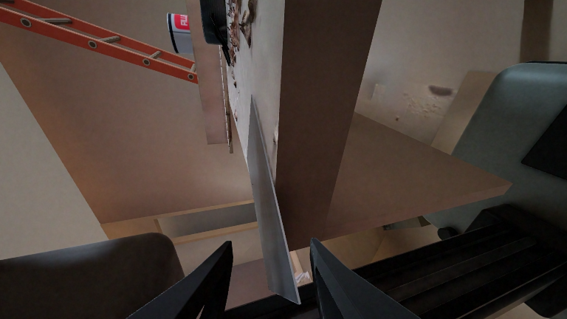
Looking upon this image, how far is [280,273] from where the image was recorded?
105 millimetres

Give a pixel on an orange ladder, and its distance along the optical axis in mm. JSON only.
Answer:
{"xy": [21, 21], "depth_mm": 885}

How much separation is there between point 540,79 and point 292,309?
61.5 cm

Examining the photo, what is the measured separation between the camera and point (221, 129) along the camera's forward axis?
0.650 metres

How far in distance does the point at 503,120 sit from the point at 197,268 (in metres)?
0.642

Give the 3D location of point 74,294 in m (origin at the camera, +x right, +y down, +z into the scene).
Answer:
(-0.138, 0.089, 0.122)

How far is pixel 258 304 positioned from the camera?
0.220 m

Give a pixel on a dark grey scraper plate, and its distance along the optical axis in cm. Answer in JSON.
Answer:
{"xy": [268, 227], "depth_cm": 12.6}

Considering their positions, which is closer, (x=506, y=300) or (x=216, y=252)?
(x=216, y=252)

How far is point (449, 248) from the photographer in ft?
0.998

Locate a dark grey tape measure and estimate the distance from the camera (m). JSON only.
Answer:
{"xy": [214, 28], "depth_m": 0.303}

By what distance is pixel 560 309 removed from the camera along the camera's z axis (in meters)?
0.316

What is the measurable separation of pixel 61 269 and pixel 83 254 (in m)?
0.013

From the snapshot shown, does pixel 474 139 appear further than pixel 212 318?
Yes

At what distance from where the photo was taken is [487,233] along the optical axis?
336 millimetres

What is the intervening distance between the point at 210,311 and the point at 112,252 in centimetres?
12.4

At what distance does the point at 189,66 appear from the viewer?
4.821 ft

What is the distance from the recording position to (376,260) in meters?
1.112

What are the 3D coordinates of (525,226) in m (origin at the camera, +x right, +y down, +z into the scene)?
(0.469, 0.130, 0.358)

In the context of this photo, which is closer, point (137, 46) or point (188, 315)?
point (188, 315)
